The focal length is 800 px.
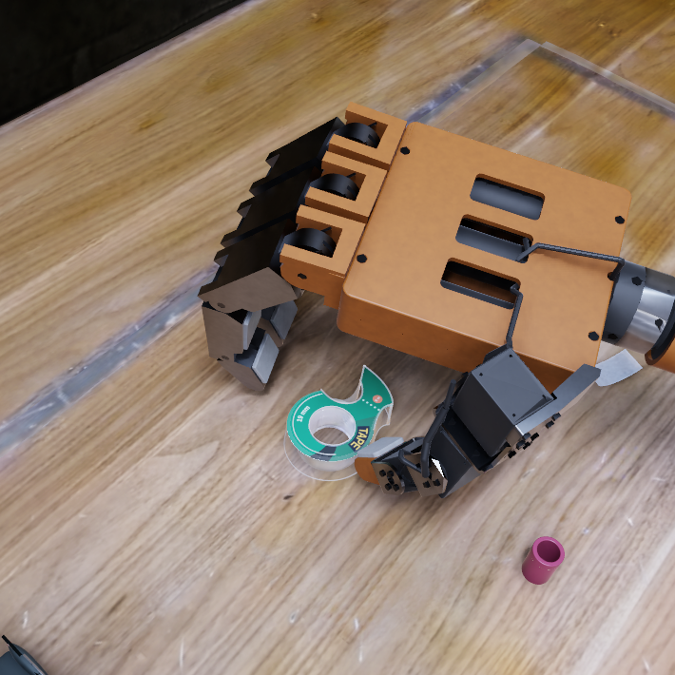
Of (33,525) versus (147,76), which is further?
(147,76)

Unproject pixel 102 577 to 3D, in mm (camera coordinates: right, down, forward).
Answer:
(-135, 137, 455)

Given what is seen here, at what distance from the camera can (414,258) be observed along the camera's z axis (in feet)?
1.285

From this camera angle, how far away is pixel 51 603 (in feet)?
1.454

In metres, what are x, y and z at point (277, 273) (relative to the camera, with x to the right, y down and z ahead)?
(-0.030, -0.031, 0.396)

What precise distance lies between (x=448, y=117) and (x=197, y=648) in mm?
529

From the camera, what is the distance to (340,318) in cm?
40.1

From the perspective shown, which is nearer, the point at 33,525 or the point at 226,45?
the point at 33,525

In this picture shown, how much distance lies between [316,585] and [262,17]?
61.8 cm

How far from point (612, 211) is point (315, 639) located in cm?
27.9

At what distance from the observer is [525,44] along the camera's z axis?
2.790 feet

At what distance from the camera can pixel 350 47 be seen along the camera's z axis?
0.825 m

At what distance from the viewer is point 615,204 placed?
41.8cm

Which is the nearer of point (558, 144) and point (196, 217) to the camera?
point (196, 217)

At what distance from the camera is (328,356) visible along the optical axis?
0.569 m

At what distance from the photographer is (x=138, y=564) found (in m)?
0.461

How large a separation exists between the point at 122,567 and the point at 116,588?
13 mm
